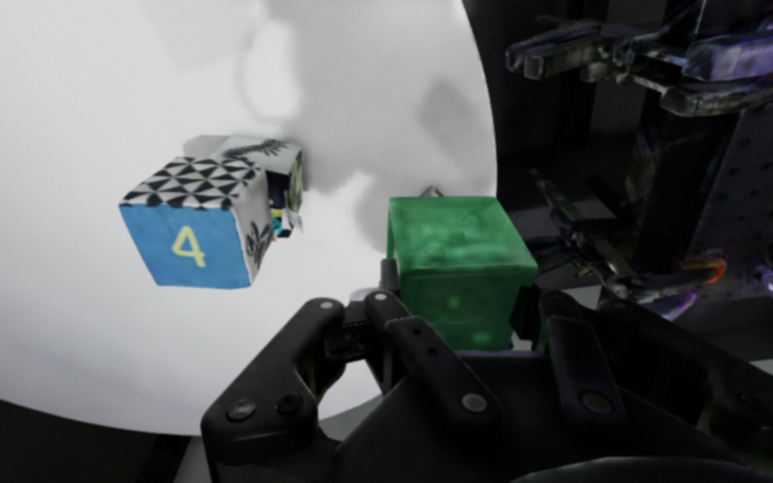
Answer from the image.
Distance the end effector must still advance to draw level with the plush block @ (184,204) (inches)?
3 inches

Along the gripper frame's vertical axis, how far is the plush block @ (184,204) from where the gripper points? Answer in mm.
up: 17 millimetres

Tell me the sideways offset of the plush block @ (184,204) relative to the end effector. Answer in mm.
left: 164 millimetres

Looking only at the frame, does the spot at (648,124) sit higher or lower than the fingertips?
higher

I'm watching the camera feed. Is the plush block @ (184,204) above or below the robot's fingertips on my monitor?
above

